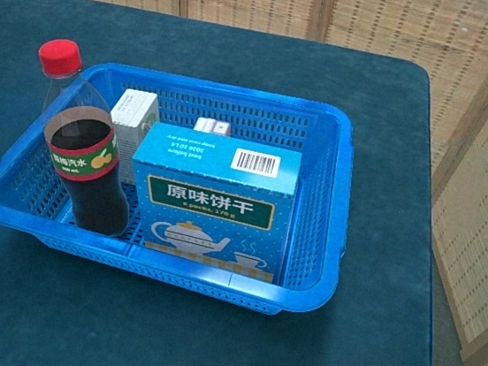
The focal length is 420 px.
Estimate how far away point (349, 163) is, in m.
0.44
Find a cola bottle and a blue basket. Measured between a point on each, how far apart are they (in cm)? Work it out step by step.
Cola bottle: pixel (69, 102), depth ≈ 34.8 cm
Blue basket: pixel (325, 131), depth ≈ 50.7 cm
Gap across the image ≈ 26.1 cm
Depth gap = 50.7 - 34.8 = 15.9 cm
Total distance = sqrt(gap across the image^2 + depth gap^2) = sqrt(26.1^2 + 15.9^2) = 30.6 cm
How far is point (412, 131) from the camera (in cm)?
63.6
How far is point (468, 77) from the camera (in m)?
1.15
